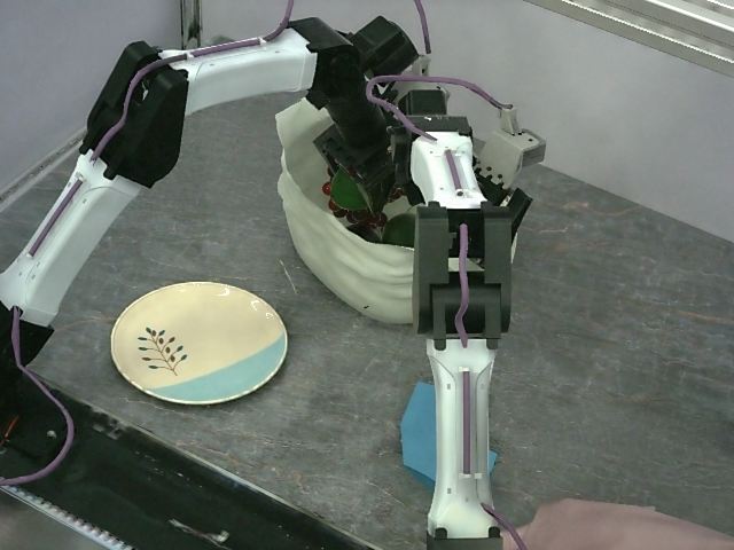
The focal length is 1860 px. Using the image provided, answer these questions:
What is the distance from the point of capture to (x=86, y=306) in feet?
7.471

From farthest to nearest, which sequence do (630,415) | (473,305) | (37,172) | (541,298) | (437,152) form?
(37,172), (541,298), (630,415), (437,152), (473,305)

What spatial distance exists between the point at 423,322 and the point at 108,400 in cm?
50.9

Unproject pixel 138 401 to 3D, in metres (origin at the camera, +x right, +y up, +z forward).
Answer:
(-0.265, -0.147, 2.160)

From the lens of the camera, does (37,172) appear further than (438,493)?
Yes

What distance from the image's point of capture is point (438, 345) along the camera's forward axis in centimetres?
180.5

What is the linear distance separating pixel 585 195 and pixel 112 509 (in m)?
0.814

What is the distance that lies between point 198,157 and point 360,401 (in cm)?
50.2

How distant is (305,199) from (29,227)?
14.96 inches

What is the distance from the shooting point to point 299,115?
2.347 meters

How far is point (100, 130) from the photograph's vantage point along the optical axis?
2.009 metres

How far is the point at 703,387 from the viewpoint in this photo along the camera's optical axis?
7.291 ft

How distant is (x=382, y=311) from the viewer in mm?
2257

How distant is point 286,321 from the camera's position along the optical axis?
2274mm

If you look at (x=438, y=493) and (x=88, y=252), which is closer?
(x=438, y=493)

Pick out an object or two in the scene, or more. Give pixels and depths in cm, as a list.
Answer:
- cream plate (168,360): 220.4 cm

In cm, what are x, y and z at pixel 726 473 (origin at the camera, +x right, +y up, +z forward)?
(40.9, -22.6, 211.9)

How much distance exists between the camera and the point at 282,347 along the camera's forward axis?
2218mm
